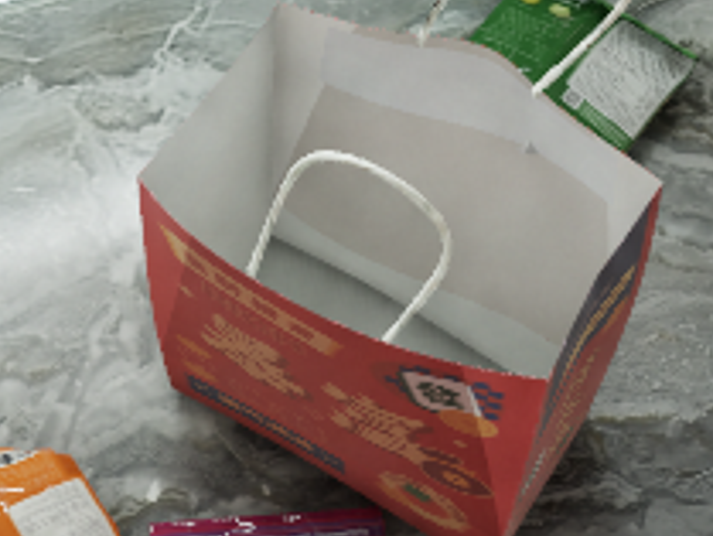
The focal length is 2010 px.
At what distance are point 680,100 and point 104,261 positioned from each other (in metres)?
0.36

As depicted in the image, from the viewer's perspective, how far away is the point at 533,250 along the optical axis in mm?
1029

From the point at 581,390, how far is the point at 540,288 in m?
0.07

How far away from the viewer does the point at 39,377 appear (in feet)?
3.71

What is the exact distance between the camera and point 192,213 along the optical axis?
0.99 meters

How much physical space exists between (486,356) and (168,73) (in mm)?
265

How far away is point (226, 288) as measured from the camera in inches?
35.88

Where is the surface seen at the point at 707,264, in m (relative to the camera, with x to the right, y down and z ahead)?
(0.206, -0.002, 1.189)

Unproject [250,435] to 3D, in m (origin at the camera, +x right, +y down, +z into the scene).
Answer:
(-0.059, 0.094, 1.124)

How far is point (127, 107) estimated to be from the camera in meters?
1.22

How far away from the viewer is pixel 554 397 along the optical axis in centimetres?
92.1

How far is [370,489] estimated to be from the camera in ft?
3.59

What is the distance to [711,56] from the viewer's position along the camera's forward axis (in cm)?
125.5
